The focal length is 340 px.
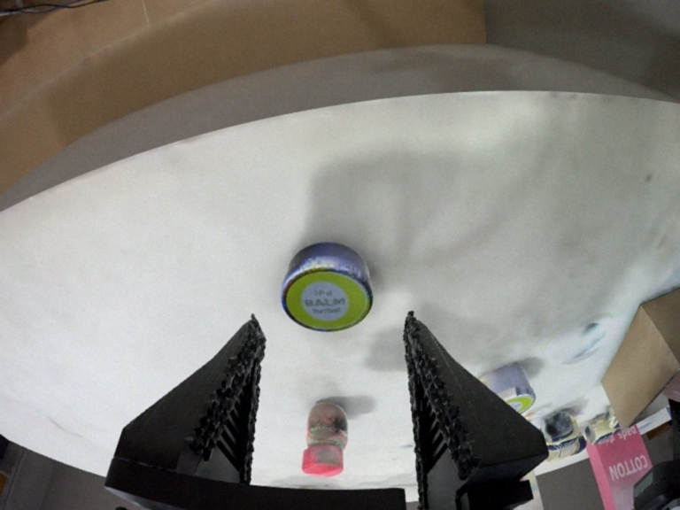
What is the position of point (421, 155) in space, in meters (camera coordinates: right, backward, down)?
(0.031, -0.122, -0.038)

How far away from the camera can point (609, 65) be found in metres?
0.488

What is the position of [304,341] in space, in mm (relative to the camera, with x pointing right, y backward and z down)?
(-20, -188, 49)

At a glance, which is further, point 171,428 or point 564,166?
point 564,166

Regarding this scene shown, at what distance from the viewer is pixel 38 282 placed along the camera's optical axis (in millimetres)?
164

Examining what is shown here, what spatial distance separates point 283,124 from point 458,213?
79mm

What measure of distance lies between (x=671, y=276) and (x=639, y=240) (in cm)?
7.2

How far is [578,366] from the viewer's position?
0.220 meters

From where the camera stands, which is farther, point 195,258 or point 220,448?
point 195,258

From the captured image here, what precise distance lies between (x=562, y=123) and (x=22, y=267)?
311mm

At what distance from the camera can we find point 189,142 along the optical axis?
0.386 ft

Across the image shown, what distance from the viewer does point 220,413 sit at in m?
0.086

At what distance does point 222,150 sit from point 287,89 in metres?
0.503

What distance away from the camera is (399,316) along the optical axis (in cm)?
17.6

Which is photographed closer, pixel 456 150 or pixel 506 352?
pixel 456 150

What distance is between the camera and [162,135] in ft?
1.529

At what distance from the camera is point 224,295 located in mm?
166
